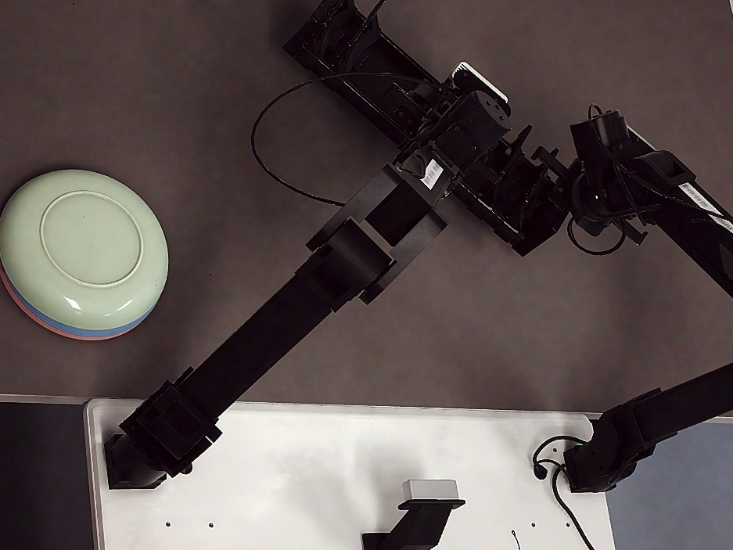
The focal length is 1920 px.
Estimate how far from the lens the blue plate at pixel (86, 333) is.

It's 2.10 m away.

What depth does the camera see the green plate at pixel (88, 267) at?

It's 2.10 m away.

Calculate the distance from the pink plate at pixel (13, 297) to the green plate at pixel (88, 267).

That's roughly 0.09 m.

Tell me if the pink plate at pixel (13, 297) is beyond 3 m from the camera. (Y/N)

N

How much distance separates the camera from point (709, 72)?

Point (709, 72) sits about 2.76 m away.

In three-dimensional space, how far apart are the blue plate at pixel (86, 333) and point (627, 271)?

That's roughly 0.79 m.

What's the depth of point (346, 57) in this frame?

The camera is 2.35 m from point (346, 57).

